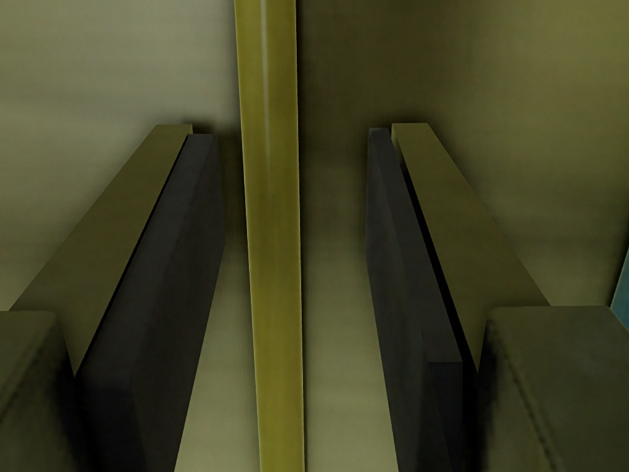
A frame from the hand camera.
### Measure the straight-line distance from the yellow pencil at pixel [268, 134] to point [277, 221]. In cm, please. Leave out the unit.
1.1

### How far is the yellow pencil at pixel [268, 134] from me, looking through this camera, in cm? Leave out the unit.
7.8

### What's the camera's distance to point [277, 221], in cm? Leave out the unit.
8.3

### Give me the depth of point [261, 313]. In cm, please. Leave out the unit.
8.9

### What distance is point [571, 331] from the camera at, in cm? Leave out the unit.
3.2

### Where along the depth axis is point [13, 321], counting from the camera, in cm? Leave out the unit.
3.3

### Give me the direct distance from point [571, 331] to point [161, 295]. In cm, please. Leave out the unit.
2.7

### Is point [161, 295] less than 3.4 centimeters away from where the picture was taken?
no

